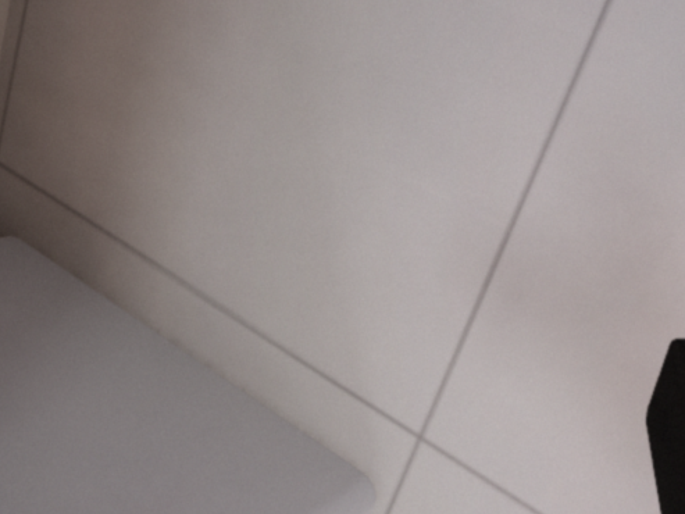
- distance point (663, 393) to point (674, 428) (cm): 0.5
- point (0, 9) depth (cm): 105.9
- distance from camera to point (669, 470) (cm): 11.5
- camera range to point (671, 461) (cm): 11.4
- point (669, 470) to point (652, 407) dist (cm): 0.9
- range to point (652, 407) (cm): 12.1
